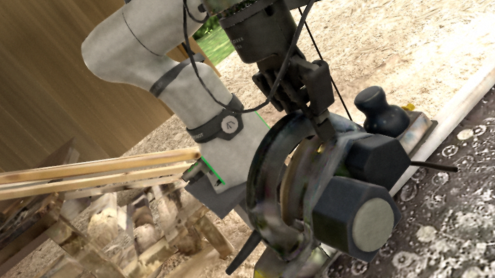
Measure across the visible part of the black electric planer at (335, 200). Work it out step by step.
True size ≈ 17.1 cm
Edge pixels: (256, 149), (389, 236)
Size in pixels = √((389 - 256)² + (236 - 149)²) = 159 px
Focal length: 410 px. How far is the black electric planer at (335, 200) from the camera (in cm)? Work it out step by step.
Depth = focal length × true size / size in pixels = 410 × 17.1 / 159 = 44.1 cm
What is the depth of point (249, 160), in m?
0.791
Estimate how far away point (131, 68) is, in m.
0.718
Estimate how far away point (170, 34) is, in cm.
70.2
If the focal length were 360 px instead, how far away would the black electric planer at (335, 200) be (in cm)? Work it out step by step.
Depth = focal length × true size / size in pixels = 360 × 17.1 / 159 = 38.7 cm
